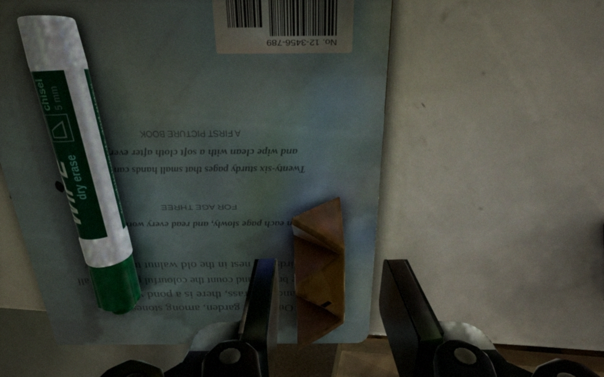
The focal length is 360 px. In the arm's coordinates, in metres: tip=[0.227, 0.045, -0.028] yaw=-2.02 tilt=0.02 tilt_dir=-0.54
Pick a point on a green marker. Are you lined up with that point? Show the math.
Green marker: at (83, 160)
Where the gripper would land: (325, 247)
Gap right in the picture ≈ -0.091 m
Gap up in the picture ≈ 0.036 m
Picture right, in the arm's axes = (cos(yaw), sin(yaw)) = (cos(-2.02), sin(-2.02)) = (-0.434, -0.901)
Picture up, in the arm's axes = (-sin(yaw), cos(yaw)) = (0.901, -0.434)
Move = gap right × picture right + gap up × picture up = -0.091 × (-0.434, -0.901) + 0.036 × (0.901, -0.434) = (0.072, 0.066) m
Goal = tip + move = (0.227, 0.045) + (0.072, 0.066) = (0.299, 0.111) m
Length of the move = √(0.072² + 0.066²) = 0.098 m
Lined up (within 0.02 m)? 0.098 ≥ 0.02, so no
